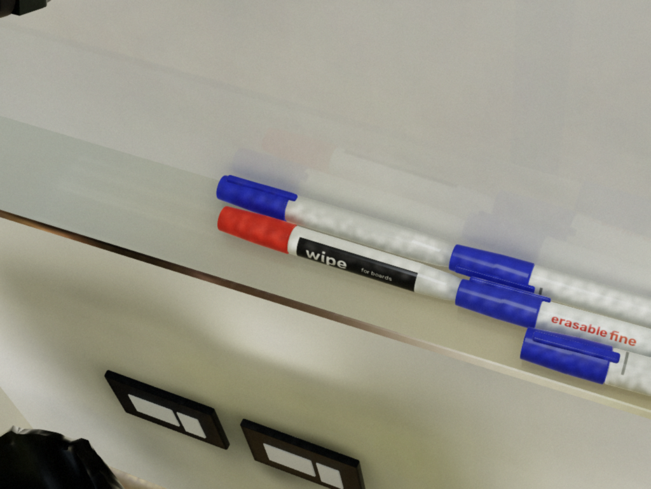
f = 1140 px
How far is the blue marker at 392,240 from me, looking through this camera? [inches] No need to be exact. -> 24 inches
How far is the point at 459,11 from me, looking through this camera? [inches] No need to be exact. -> 19 inches
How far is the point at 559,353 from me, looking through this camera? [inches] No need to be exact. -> 22 inches
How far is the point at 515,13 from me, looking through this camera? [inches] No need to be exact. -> 18 inches
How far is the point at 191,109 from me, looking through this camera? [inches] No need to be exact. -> 24 inches
